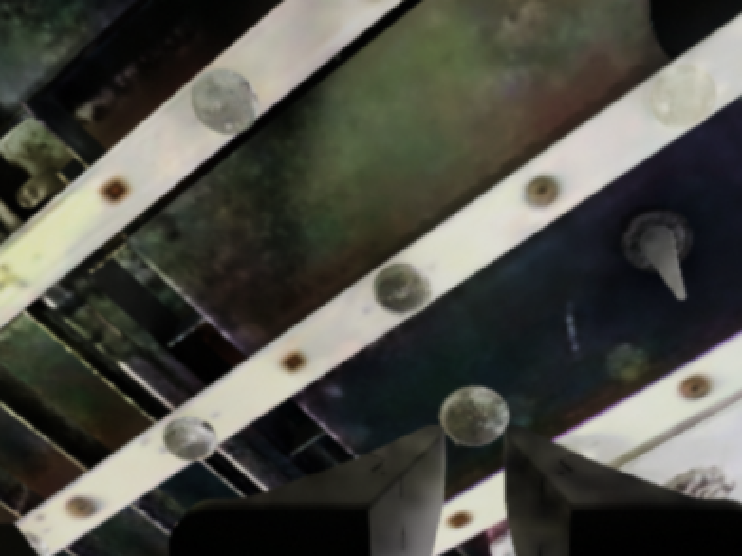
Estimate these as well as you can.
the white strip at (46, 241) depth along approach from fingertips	3.6 centimeters
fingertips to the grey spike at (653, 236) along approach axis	3.6 centimeters
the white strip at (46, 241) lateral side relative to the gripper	left
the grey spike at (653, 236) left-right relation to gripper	right
